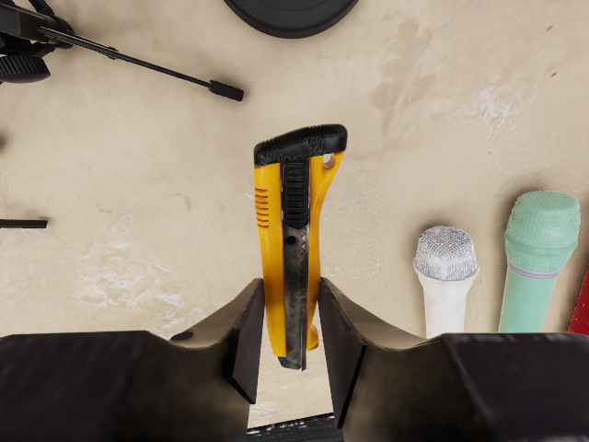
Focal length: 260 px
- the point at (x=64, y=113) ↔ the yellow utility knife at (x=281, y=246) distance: 7.8 inches
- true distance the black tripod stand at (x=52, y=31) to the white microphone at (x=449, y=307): 12.8 inches
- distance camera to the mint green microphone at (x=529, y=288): 9.3 inches
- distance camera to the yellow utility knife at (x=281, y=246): 5.0 inches
